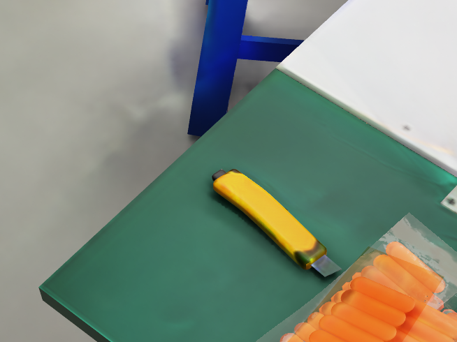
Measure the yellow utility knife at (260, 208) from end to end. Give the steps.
Physical size: about 15.0 cm
Edge pixels: (218, 171), (333, 273)
Apparent size = sqrt((333 - 218)^2 + (273 - 171)^2) = 154 px
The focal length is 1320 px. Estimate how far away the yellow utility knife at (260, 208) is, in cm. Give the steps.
Depth = focal length * physical size / apparent size = 1320 * 15.0 / 154 = 128.6 cm
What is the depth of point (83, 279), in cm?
119.7
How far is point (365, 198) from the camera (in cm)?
124.8
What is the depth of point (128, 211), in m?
1.24
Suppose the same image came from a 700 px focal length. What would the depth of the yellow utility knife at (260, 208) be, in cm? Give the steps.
Depth = focal length * physical size / apparent size = 700 * 15.0 / 154 = 68.2 cm
